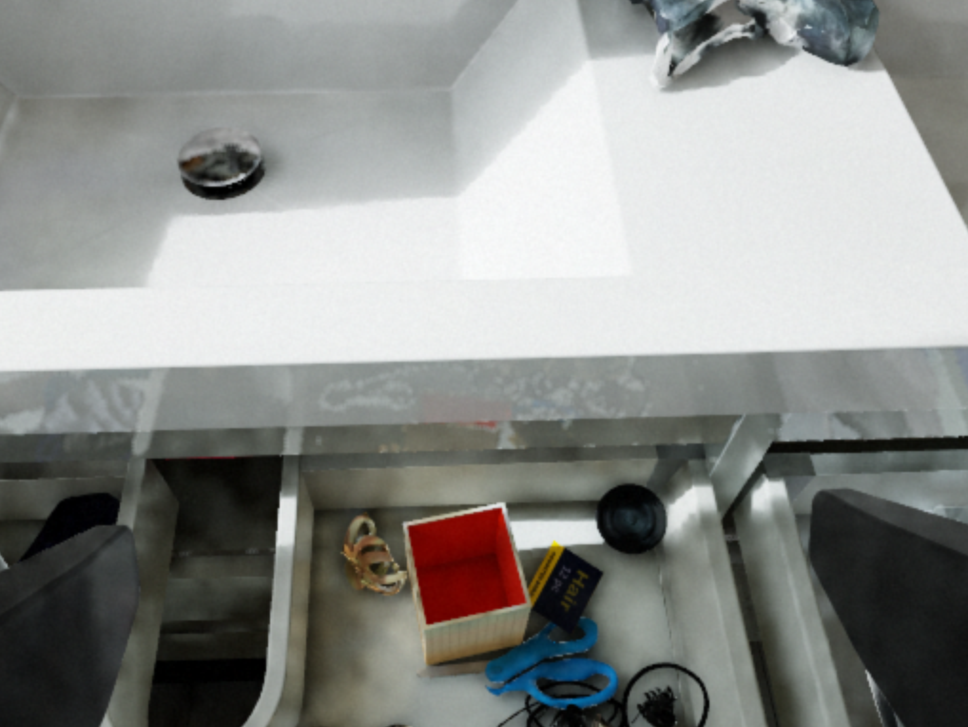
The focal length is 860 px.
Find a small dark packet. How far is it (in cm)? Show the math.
Position in the image: (565, 587)
Opposite edges: (545, 618), (579, 557)
Apparent size = √((579 - 545)² + (618 - 557)²) = 70 px
Physical size ≈ 5.3 cm
Distance from the camera = focal length · physical size / apparent size = 860 · 5.3 / 70 = 65.1 cm
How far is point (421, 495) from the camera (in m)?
0.653
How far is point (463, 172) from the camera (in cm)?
68.3
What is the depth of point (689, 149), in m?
0.531
